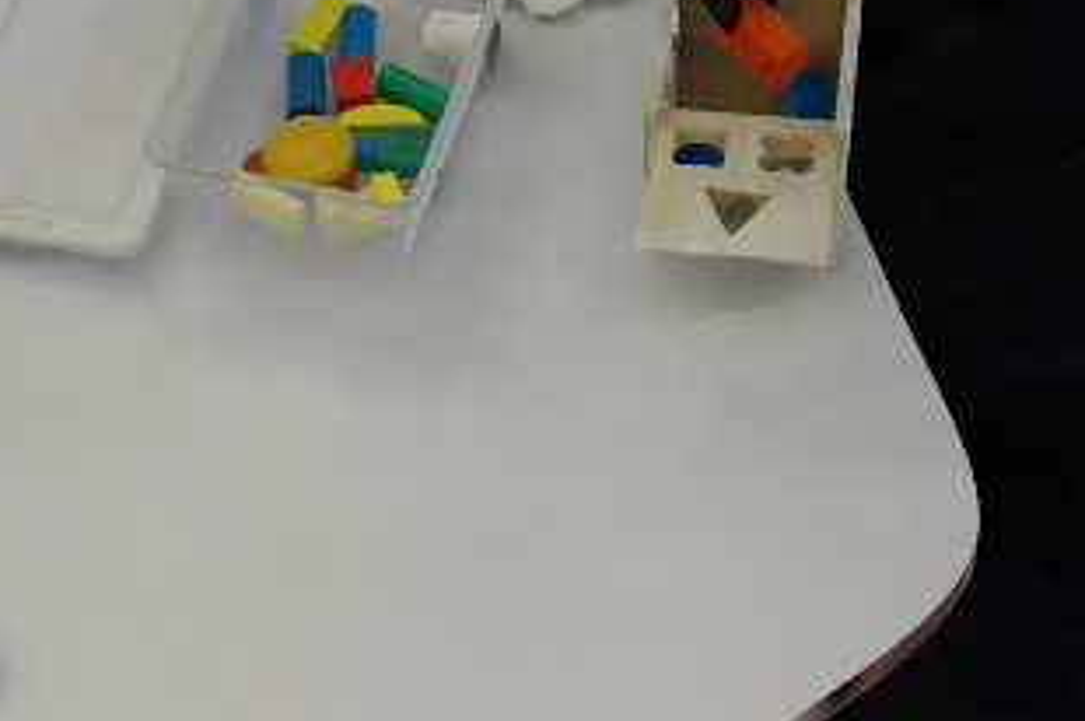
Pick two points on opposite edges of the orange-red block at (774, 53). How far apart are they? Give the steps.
Real span: about 5.8 cm
Edge pixels: (738, 17), (797, 76)
Span in pixels = sqrt((797 - 738)^2 + (76 - 17)^2) = 83 px
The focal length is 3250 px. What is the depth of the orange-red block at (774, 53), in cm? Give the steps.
Depth = focal length * real span / span in pixels = 3250 * 5.8 / 83 = 227.1 cm
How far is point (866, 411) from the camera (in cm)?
225.7
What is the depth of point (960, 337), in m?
3.277
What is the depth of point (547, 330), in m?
2.319
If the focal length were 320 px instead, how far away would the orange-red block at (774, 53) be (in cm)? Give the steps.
Depth = focal length * real span / span in pixels = 320 * 5.8 / 83 = 22.4 cm
